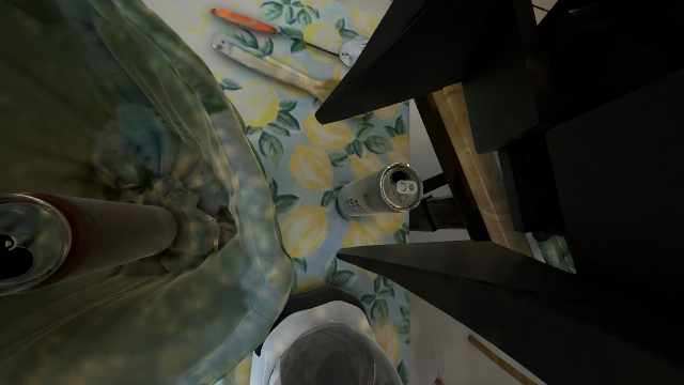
> From this vantage point, how far off is the metal slotted spatula at (354, 50)?
A. 0.421 m
B. 0.294 m
C. 0.206 m
D. 0.601 m
A
> What's the depth to the wooden slotted utensil at (227, 43)?
A. 0.235 m
B. 0.162 m
C. 0.111 m
D. 0.341 m
D
> What's the depth of the crumpled waste at (195, 221) in this frame?
A. 0.275 m
B. 0.540 m
C. 1.060 m
A
> So how far away from us is the spot at (561, 65) in this picture?
A. 0.036 m
B. 0.067 m
B
> Can you tell how far the silver can at (395, 190) is from the camera?
A. 0.246 m
B. 0.464 m
A
> In the actual world, the crumpled waste at (195, 221) is how far from the metal slotted spatula at (354, 50)?
A. 0.831 m
B. 0.396 m
B
